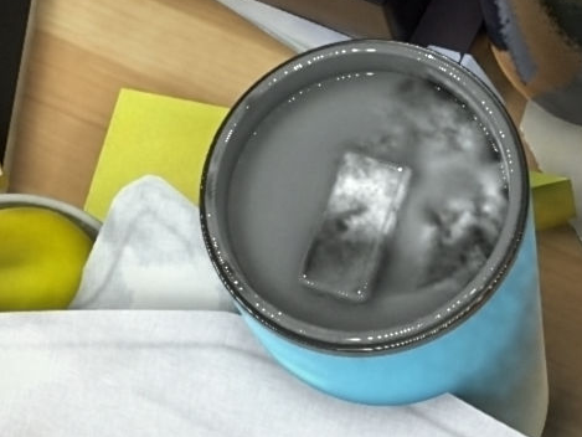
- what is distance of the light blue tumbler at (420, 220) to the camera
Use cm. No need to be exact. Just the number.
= 70
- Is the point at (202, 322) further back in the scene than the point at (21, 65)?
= No.
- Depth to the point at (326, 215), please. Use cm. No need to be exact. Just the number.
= 70
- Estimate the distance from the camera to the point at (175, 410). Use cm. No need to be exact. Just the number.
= 73
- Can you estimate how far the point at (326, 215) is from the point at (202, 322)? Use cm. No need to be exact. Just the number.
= 6
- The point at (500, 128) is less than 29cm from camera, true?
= No.
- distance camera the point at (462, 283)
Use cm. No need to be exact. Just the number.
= 69
